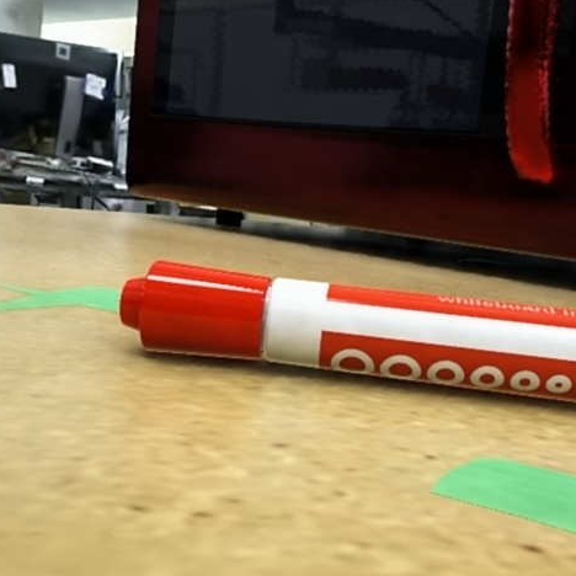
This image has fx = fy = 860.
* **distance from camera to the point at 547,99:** 0.394 meters
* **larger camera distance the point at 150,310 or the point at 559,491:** The point at 150,310
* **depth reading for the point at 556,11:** 0.385 meters
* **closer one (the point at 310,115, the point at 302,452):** The point at 302,452
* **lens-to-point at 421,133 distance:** 0.474 meters
